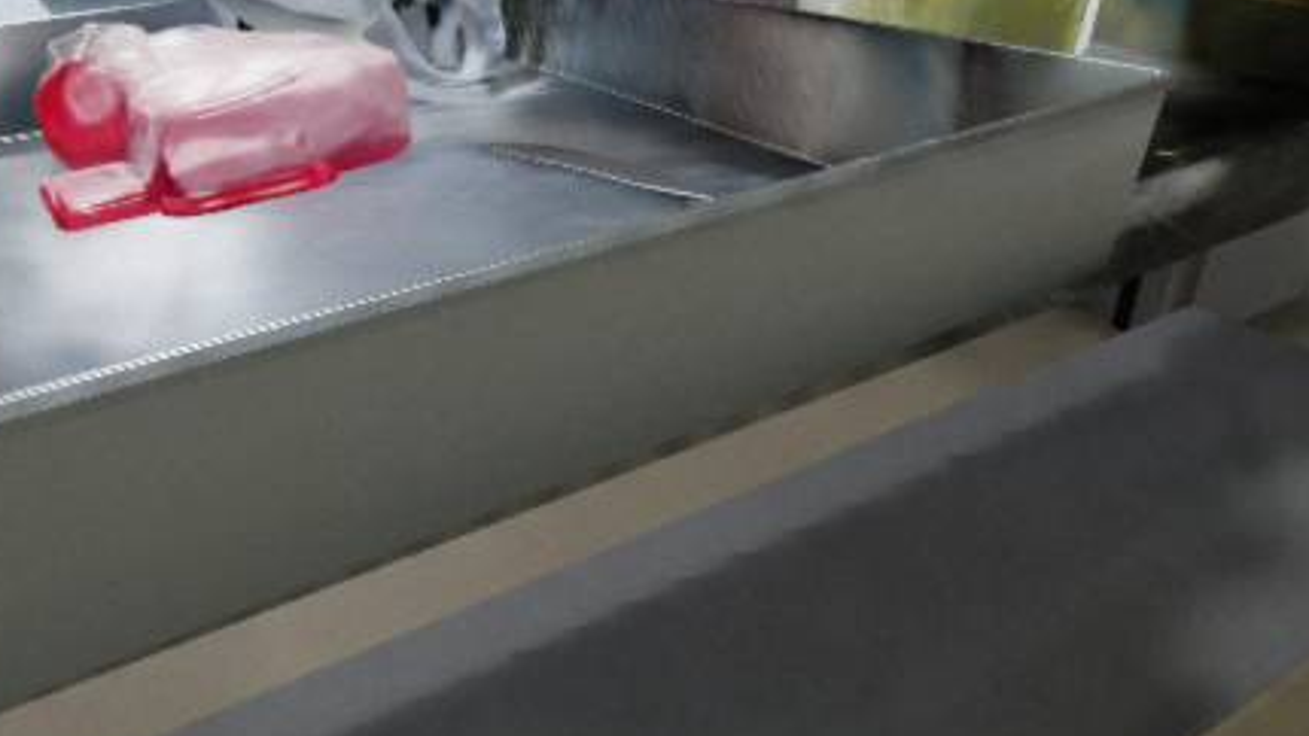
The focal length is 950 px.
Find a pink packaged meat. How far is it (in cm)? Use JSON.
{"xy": [199, 120], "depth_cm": 35.0}
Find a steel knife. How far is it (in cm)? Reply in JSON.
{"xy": [646, 177], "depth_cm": 34.8}
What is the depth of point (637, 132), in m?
0.410
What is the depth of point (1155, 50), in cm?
48.3
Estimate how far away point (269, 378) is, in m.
0.152
